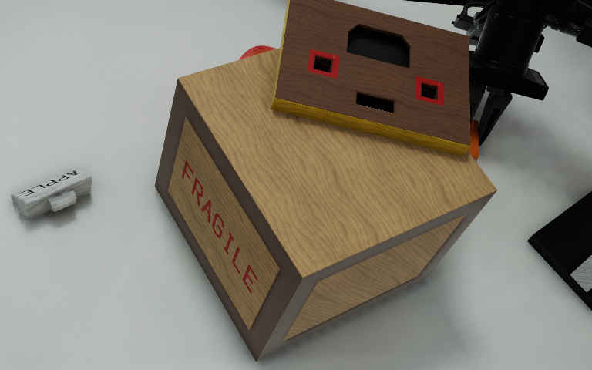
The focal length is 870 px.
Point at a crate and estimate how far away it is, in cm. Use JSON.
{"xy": [307, 194], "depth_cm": 67.7}
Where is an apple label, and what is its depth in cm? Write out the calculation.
Location: (78, 181)
Edge pixels: (18, 208), (91, 178)
Apparent span = sqrt((91 - 18)^2 + (208 - 178)^2) = 79 px
True span: about 7.0 cm
Depth = focal length * true span / apparent span = 870 * 7.0 / 79 = 77.1 cm
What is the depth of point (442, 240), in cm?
76.9
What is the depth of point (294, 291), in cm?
65.5
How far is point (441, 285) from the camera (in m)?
0.86
